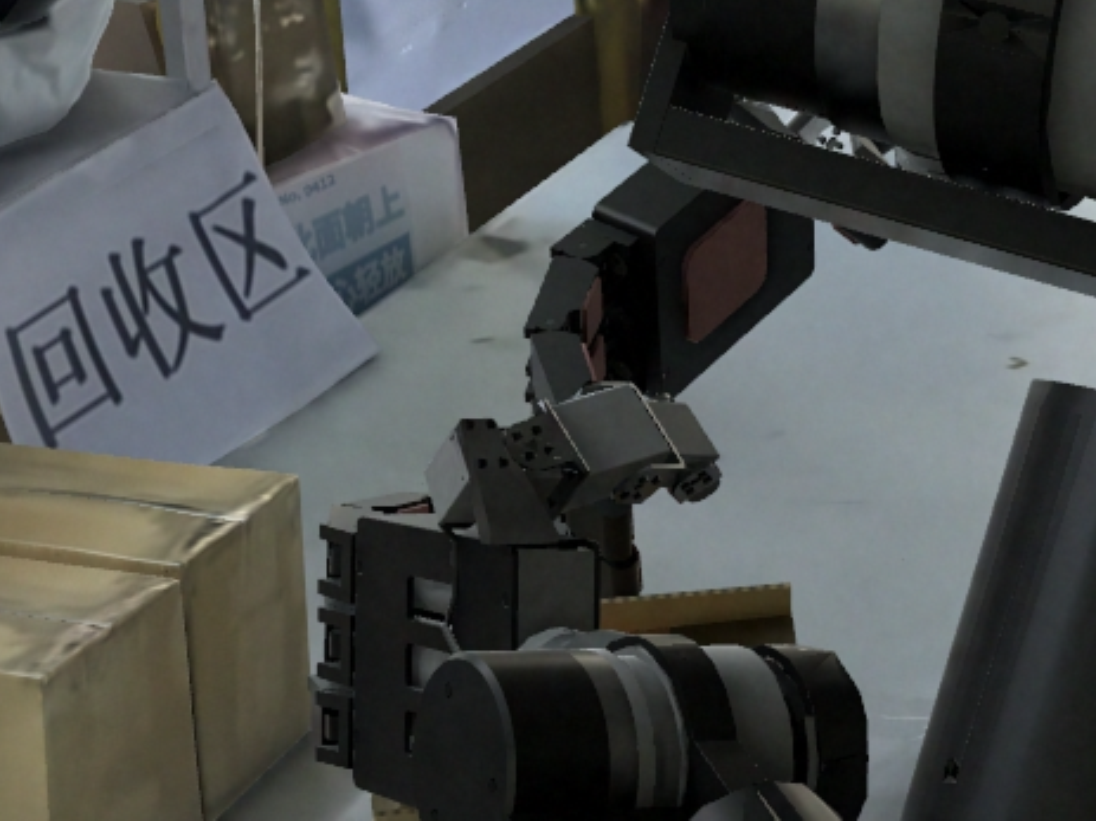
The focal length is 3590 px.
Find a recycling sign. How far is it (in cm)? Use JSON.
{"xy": [190, 280], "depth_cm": 223.1}
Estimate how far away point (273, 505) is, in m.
1.788
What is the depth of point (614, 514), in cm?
158.1
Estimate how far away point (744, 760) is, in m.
1.108
